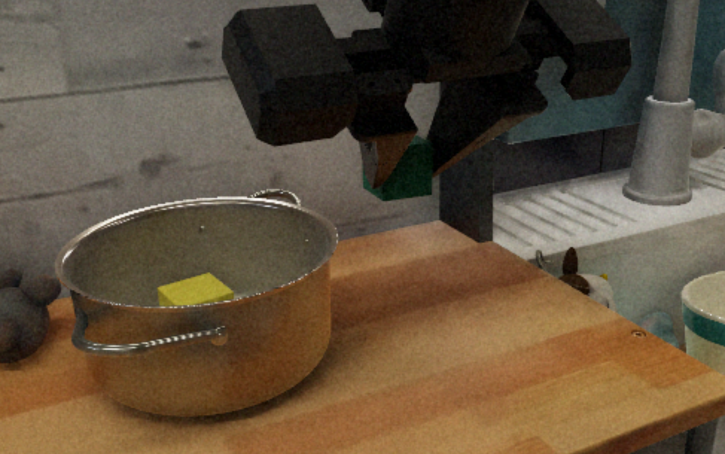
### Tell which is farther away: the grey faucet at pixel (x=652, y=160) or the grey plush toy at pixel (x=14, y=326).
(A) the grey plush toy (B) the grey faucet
B

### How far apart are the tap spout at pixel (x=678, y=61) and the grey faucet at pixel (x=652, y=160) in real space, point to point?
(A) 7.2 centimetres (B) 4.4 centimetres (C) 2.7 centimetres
A

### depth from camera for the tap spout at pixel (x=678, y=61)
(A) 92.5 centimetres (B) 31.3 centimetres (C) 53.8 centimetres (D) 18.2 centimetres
C

